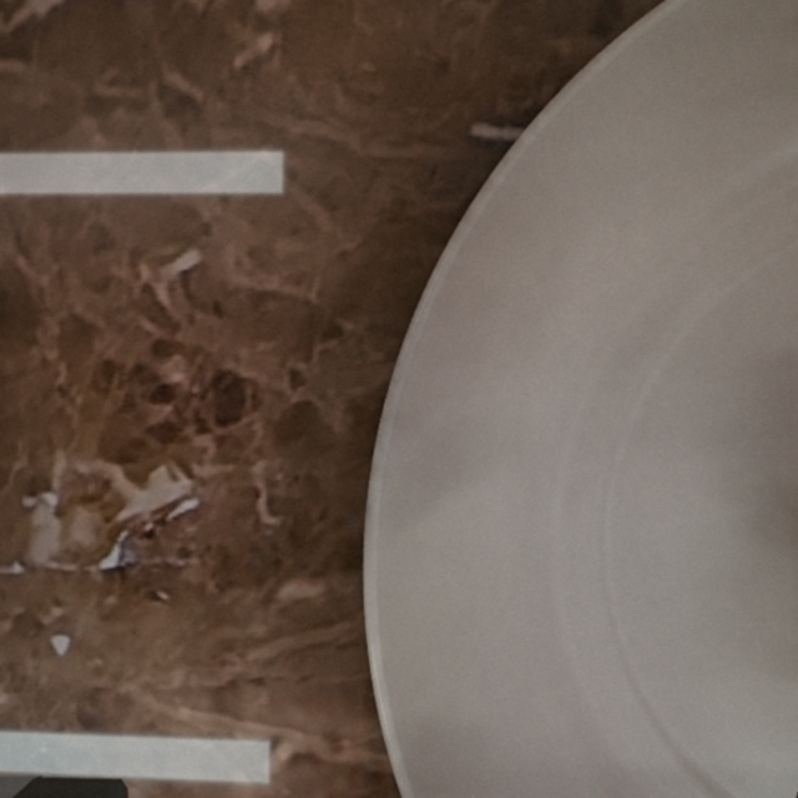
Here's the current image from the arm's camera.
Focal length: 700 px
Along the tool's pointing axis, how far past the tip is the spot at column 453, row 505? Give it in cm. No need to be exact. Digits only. 6
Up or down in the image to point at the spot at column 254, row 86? up
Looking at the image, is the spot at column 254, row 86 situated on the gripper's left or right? left
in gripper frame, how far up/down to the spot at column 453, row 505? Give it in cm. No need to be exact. 3 up
